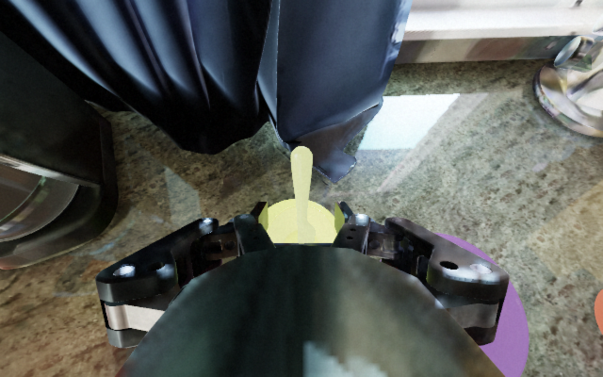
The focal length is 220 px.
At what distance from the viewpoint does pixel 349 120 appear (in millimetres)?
392

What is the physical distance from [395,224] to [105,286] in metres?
0.121

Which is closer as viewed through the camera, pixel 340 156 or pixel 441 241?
pixel 441 241

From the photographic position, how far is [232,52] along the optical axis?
1.033 ft

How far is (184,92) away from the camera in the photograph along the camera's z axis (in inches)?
15.05

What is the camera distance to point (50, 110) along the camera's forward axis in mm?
281

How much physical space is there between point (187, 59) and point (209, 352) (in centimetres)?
37.9

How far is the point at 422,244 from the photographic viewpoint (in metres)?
0.098

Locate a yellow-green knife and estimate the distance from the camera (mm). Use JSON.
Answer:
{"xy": [298, 156], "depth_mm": 212}

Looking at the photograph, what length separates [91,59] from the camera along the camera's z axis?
333 mm

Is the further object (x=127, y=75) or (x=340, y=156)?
(x=127, y=75)

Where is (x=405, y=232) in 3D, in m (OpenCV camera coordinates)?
(0.051, 0.022, 0.109)

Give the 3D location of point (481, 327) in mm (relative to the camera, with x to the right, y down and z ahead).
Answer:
(60, 47, 74)

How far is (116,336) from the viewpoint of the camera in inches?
2.96

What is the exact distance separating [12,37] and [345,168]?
1.676 feet

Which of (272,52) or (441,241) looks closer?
(441,241)

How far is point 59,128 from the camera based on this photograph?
0.285 m

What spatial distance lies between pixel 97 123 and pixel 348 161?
0.414 m
